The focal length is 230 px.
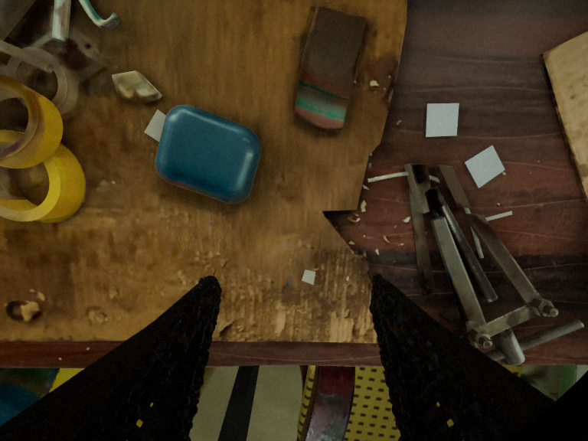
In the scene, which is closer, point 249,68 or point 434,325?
point 434,325

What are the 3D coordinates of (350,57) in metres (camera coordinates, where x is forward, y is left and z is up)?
(0.127, -0.032, 0.091)

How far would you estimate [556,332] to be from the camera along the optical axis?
14.3 cm

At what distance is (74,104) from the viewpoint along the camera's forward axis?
0.430 ft

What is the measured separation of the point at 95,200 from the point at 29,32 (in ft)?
0.326

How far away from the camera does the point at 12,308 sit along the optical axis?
152 millimetres

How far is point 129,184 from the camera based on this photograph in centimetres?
14.2

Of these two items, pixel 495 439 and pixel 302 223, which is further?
pixel 302 223

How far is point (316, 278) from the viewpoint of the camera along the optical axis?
0.501 feet

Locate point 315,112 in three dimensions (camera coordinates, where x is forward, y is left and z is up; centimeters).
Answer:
(13.1, -1.3, 6.3)

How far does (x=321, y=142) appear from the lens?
0.461ft

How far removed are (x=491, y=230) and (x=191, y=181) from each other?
0.181 meters

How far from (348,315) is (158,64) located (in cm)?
19.7

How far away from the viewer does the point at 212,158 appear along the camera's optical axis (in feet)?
0.399

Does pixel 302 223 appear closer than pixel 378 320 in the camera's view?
No

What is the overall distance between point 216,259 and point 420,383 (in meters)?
0.123

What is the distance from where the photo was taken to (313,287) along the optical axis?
15.4 centimetres

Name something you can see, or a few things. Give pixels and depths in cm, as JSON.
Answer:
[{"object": "clear tape ring", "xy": [63, 99], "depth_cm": 12.5}, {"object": "yellow tape roll", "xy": [45, 137], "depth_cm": 11.6}, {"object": "metal bearing puller", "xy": [489, 305], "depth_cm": 14.9}, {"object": "brown block", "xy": [331, 62], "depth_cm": 12.7}, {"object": "blue case", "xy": [229, 158], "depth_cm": 12.2}, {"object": "crumpled tape", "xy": [144, 94], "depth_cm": 12.9}]
